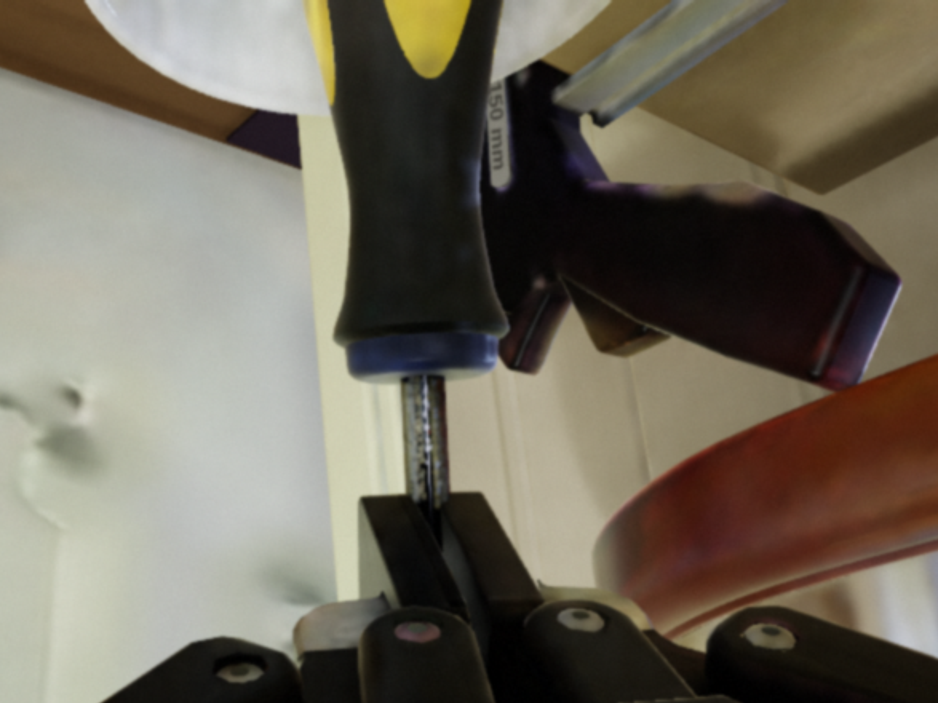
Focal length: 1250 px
Question: How far would the fingers have to move in a straight line to touch the grey strip? Reply in plain English.
Answer: About 0.235 meters from the grey strip.

